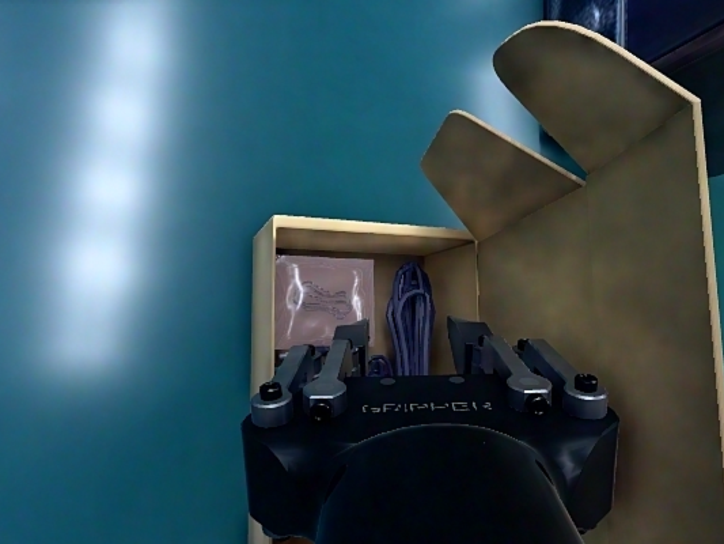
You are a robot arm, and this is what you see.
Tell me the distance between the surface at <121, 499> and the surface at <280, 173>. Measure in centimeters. Around 17.1 cm.
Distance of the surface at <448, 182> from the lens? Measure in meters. It's 0.204 m away.
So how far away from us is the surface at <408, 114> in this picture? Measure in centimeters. Around 29.2 cm.
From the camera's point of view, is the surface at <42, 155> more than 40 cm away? No
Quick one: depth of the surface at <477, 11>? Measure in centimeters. Somewhere near 32.0 cm.
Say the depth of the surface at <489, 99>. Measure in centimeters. I'd say 31.6 cm.
